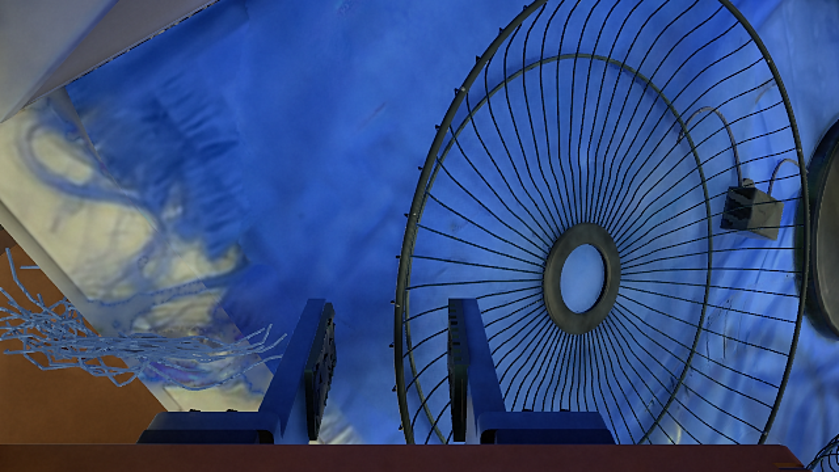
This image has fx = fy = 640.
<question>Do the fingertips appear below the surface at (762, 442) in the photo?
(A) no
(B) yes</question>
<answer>A</answer>
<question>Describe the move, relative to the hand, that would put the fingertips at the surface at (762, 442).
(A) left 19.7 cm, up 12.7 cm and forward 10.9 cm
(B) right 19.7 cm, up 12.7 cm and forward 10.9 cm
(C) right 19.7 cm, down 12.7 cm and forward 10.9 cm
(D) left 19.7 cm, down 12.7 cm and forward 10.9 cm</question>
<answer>C</answer>
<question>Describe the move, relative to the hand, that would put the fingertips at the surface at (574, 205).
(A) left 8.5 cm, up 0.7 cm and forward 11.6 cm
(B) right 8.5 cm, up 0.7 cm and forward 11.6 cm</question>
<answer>B</answer>
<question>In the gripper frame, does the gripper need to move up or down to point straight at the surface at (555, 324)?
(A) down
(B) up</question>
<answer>A</answer>
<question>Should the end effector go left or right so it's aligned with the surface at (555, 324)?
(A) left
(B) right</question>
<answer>B</answer>
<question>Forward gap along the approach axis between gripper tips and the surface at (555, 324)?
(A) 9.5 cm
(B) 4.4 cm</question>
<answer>A</answer>
